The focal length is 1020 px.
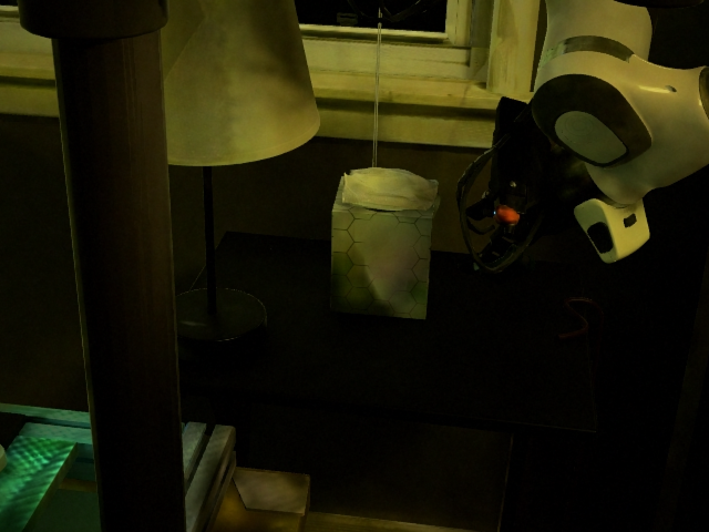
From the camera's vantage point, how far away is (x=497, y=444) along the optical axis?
5.264ft

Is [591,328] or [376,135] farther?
[591,328]

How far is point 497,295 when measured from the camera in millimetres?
1233

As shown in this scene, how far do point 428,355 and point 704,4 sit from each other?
56.9 centimetres

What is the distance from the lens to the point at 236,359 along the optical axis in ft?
3.553

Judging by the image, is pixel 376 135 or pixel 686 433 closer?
pixel 686 433

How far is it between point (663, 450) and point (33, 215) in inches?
40.13

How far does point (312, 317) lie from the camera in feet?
3.842

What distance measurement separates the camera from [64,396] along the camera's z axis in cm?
167.5

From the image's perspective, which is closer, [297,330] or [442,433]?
[297,330]

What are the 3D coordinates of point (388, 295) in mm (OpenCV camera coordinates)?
(38, 33, 1165)

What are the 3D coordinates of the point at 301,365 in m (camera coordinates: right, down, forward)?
(-0.056, 0.105, 1.081)

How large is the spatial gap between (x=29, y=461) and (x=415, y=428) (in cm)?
91.6

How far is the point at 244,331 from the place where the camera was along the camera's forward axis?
108.1cm

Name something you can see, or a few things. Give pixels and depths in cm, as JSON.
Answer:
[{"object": "reddish cord", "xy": [566, 336], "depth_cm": 113.9}, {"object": "tissue box", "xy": [366, 237], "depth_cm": 113.4}, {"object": "crumpled tissue", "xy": [368, 188], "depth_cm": 114.2}]

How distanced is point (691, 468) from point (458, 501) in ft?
1.871

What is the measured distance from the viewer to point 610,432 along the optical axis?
1567 millimetres

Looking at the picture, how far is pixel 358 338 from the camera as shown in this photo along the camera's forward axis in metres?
1.133
